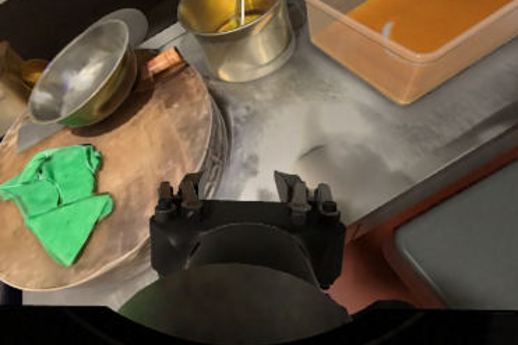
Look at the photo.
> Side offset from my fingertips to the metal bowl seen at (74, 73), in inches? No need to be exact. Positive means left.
+12
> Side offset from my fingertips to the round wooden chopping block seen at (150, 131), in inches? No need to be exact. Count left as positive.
+5
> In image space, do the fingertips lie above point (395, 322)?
yes
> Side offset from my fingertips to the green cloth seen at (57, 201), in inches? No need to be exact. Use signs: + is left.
+10
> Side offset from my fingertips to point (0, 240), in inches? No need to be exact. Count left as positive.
+14
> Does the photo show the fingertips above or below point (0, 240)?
above
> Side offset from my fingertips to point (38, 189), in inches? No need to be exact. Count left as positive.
+12
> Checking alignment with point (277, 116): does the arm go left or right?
right
